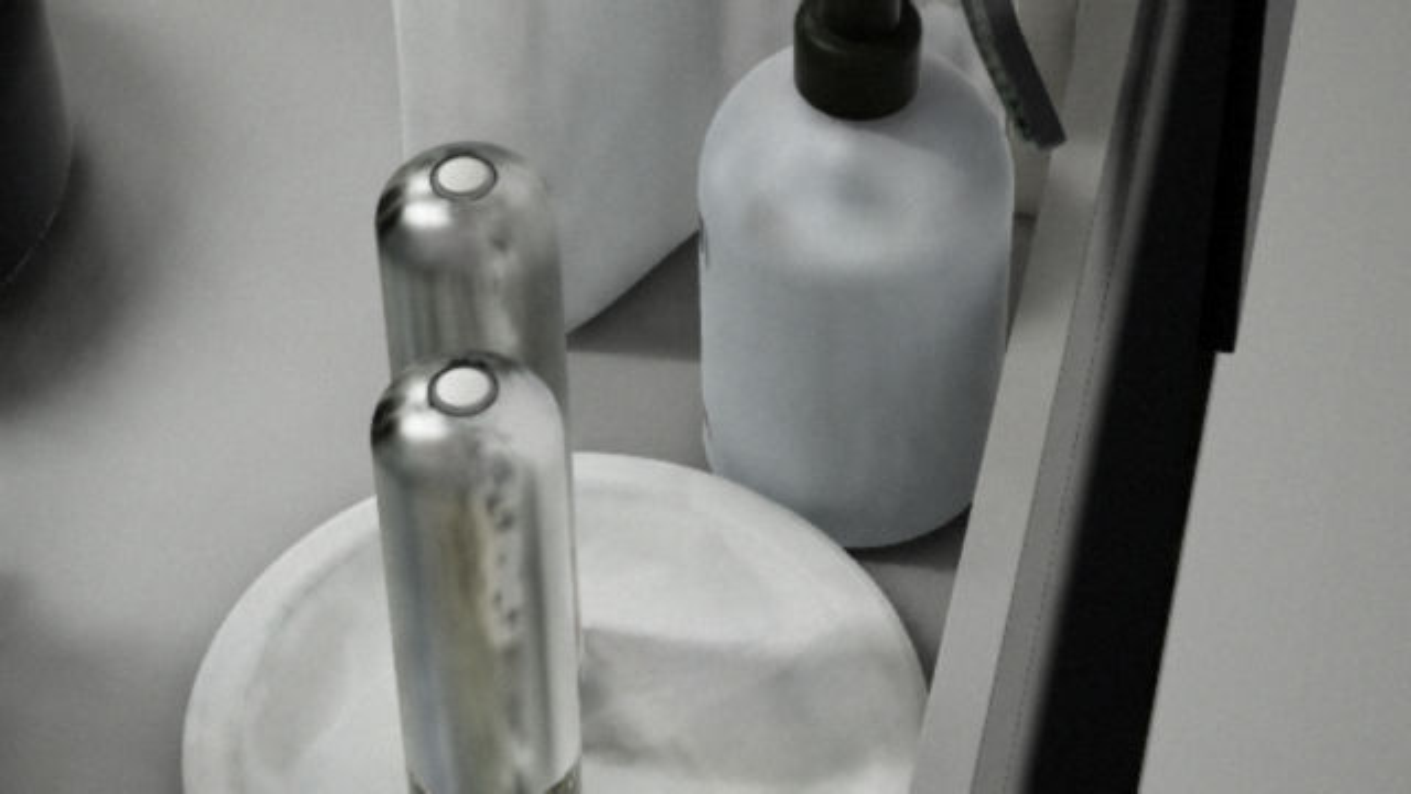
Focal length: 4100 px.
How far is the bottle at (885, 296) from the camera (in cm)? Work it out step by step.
Actual span ≈ 9.5 cm
Edges: (701, 296), (1007, 296)
Span in the image = 1007 − 701 = 306 px
Depth = focal length × actual span / span in the image = 4100 × 9.5 / 306 = 127.3 cm
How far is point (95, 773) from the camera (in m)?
1.27
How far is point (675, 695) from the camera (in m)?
1.28
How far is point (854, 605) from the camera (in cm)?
128.3
